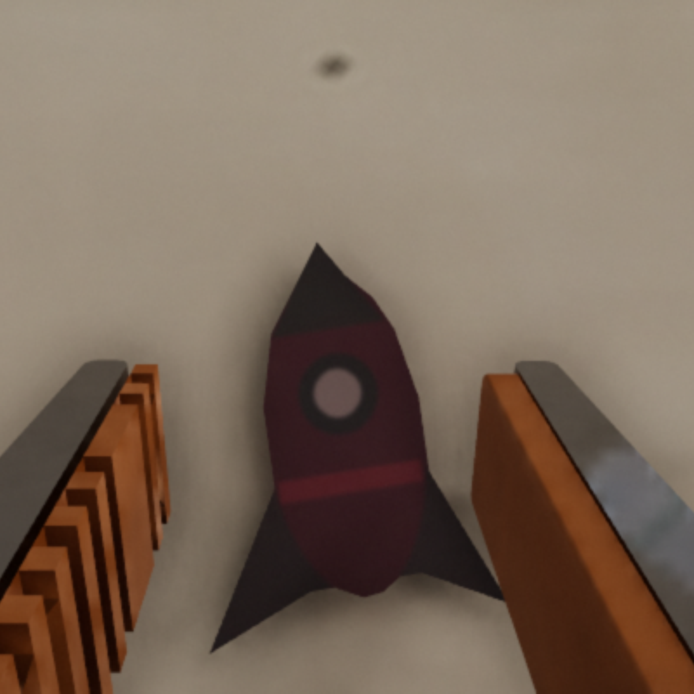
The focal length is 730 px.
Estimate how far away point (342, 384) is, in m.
0.086
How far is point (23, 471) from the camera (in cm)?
5.0
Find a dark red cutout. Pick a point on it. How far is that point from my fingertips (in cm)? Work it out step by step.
Where the fingertips would meet: at (321, 436), depth: about 7.0 cm
Dark red cutout: at (344, 460), depth: about 8.4 cm
Forward = object depth - fingertip depth = 8.4 - 7.0 = 1.4 cm
Right of the fingertips: about 0.3 cm
Down from the fingertips: about 0.5 cm
Total distance = sqrt(forward^2 + right^2 + down^2) = sqrt(1.4^2 + 0.3^2 + 0.5^2) = 1.5 cm
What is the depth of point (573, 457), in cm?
5.2
